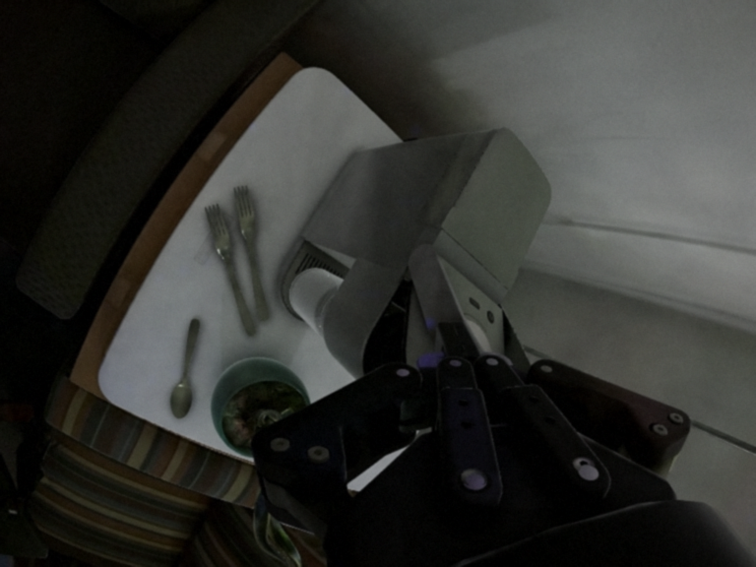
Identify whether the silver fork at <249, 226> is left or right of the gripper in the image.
Left.

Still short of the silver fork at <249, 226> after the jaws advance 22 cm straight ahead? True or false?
True.

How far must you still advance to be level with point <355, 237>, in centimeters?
~24.4 cm.

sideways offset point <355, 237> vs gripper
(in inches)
Left 2.3 in.

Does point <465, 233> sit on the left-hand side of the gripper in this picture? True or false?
False.

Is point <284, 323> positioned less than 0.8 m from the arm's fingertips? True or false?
True.

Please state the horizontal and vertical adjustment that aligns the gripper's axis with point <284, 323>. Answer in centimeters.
Left 17.8 cm / down 14.7 cm.

